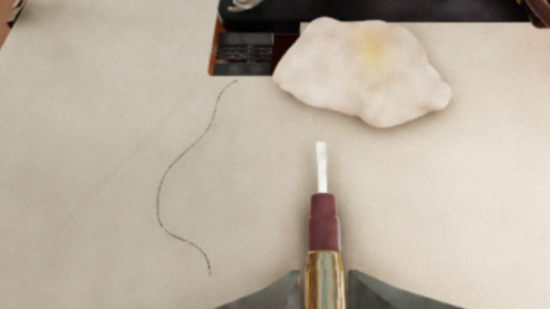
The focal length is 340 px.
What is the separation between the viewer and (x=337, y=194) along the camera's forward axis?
131 millimetres

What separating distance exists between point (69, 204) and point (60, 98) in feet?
0.172

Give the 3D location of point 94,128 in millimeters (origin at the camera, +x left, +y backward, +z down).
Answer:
(76, -153, -11)

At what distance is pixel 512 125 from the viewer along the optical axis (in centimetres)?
13.6

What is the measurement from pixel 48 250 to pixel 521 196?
0.176 m

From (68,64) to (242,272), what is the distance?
12.9 cm

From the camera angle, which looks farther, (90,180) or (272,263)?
(90,180)

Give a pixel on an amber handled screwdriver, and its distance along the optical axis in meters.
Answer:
(324, 256), 0.111 meters

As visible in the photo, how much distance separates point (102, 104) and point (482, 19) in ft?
0.611

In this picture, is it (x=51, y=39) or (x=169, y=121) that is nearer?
(x=169, y=121)

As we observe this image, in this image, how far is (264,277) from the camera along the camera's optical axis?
12.1cm

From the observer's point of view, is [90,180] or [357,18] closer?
[90,180]

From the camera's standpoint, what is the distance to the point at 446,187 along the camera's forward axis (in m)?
0.128

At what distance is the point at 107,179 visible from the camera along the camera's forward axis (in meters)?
0.142

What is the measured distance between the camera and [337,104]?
144mm

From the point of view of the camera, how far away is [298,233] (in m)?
0.126

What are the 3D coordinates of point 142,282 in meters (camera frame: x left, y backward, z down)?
(0.045, -0.124, 0.044)

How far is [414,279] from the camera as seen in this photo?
0.116m
